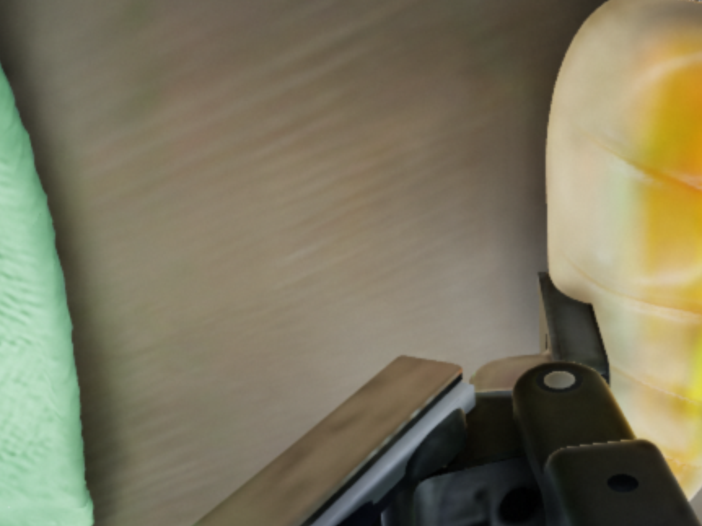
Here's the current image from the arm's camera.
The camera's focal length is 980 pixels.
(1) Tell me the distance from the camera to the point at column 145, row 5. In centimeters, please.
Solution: Around 15.4 cm
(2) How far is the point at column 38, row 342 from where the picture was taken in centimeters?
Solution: Around 18.5 cm
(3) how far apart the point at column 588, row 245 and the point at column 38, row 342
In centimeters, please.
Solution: Around 10.3 cm
